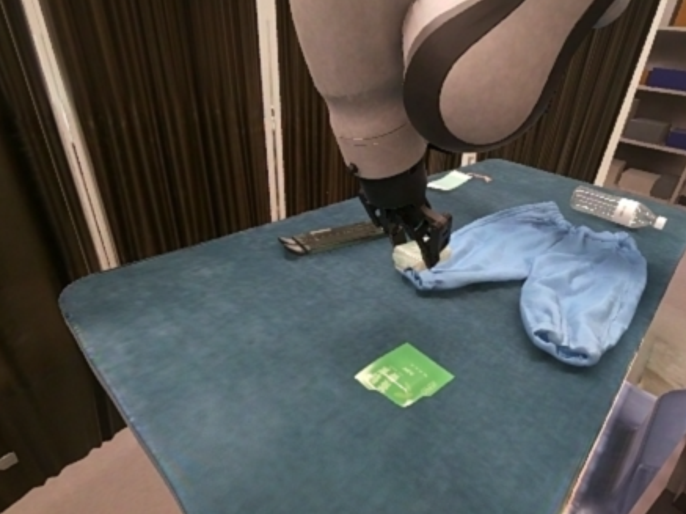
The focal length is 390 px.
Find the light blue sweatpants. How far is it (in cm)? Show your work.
Position in the image: (572, 291)
Edges: (459, 229), (632, 316)
Size in the image = √((632 − 459)² + (316 − 229)²) = 194 px
Physical size ≈ 36.6 cm
Depth = focal length × physical size ÷ size in the image = 390 × 36.6 ÷ 194 = 73.6 cm
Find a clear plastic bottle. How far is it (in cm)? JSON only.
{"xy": [631, 219], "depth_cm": 97.3}
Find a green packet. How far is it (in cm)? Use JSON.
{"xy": [399, 376], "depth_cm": 48.1}
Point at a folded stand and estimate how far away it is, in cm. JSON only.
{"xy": [327, 242], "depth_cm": 74.7}
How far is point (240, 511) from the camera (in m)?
0.34
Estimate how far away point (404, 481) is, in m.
0.37
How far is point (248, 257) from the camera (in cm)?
70.6
